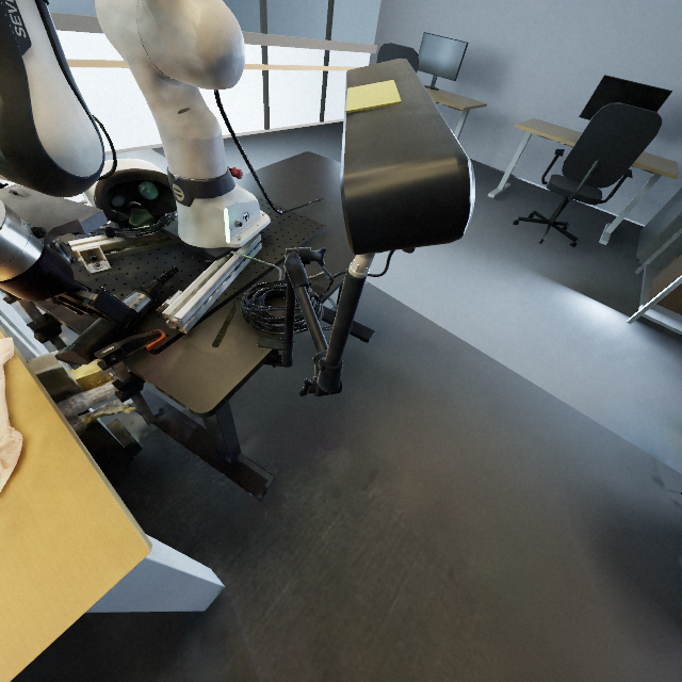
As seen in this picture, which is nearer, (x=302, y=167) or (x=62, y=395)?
(x=62, y=395)

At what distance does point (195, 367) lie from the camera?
0.537 metres

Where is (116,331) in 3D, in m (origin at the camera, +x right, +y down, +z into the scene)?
(-0.389, -0.016, 0.518)

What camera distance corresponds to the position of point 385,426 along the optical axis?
1451 millimetres

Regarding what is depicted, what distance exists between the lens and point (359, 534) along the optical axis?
1139 millimetres

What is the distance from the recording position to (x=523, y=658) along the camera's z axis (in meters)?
0.977

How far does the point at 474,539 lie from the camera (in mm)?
1184

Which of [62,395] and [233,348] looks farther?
[62,395]

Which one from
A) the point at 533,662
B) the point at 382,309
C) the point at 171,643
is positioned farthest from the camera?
the point at 382,309

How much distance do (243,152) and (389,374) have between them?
1266 millimetres

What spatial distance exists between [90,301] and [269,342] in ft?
0.913

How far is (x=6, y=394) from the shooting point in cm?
51.1

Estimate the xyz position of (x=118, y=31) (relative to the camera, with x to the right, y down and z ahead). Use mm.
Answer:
(-335, -467, 452)

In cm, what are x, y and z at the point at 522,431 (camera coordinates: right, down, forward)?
(94.0, 46.6, 154.9)

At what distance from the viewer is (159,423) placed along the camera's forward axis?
45.87 inches

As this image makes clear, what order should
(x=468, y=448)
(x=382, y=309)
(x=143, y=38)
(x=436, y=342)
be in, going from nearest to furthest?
(x=143, y=38), (x=468, y=448), (x=436, y=342), (x=382, y=309)

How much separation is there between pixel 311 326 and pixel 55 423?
471 millimetres

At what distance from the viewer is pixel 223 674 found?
0.862 meters

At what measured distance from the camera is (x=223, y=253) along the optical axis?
0.669 meters

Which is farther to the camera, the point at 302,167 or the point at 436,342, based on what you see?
the point at 436,342

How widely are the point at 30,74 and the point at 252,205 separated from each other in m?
0.478

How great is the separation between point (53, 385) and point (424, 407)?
146.5 centimetres

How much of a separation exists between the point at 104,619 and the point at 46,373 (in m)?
0.757
